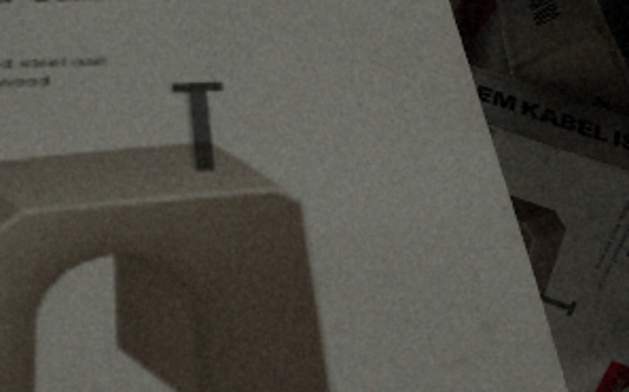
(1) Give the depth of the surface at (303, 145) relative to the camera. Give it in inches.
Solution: 5.0 in
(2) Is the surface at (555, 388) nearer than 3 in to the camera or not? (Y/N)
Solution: N
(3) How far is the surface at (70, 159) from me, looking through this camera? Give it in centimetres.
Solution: 12.4 cm
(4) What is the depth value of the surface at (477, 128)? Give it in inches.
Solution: 5.2 in
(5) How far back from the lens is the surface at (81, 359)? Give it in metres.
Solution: 0.109 m
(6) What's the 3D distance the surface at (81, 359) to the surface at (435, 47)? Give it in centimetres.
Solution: 4.8 cm
